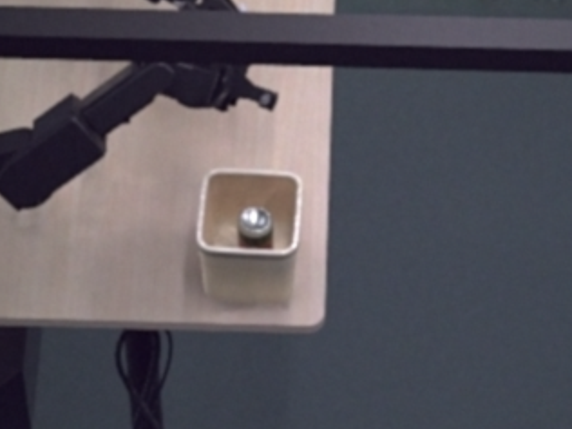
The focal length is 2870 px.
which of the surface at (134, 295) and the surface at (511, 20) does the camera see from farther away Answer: the surface at (134, 295)
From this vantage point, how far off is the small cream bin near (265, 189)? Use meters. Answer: 4.55 m
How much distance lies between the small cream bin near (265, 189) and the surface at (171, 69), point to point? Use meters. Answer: 0.35 m
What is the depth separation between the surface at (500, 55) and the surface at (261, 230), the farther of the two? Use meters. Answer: 1.46 m
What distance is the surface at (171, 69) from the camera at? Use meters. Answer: 4.27 m
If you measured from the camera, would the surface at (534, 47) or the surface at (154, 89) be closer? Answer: the surface at (534, 47)
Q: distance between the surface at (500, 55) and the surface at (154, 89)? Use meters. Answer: 1.36 m
